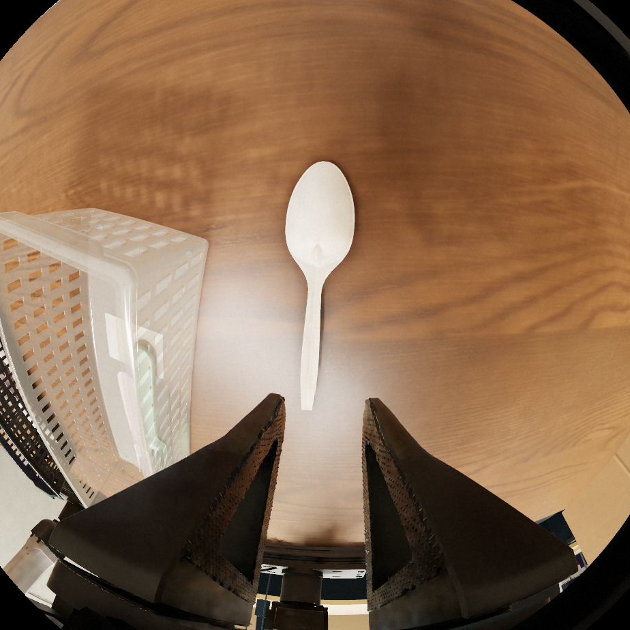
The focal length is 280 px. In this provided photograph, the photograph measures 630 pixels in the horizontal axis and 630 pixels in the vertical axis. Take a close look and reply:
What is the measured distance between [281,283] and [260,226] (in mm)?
36

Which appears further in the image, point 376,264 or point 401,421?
point 401,421

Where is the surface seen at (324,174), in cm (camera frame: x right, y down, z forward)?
(0.4, -7.3, 13.5)

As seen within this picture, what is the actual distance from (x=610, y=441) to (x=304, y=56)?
0.591 meters

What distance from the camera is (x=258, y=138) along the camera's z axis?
13.3 cm

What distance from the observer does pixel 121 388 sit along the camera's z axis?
0.682ft

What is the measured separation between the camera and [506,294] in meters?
0.160

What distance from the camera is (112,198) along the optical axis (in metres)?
0.150

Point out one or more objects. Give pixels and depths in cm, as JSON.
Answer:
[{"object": "dark basket", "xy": [39, 461], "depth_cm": 22.3}, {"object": "white spoon", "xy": [325, 222], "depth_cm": 13.8}, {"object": "translucent white basket", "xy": [161, 286], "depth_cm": 17.2}]

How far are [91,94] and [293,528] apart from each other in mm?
515

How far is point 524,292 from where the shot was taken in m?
0.157

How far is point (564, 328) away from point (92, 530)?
27.4cm

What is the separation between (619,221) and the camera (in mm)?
122

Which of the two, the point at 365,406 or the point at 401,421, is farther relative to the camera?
the point at 401,421

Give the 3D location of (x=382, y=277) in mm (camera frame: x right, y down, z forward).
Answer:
(40, -22, 162)

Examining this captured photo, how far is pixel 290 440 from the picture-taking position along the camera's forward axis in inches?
8.96

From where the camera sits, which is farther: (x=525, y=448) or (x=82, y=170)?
(x=525, y=448)

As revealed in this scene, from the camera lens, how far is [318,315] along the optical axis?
0.170 m
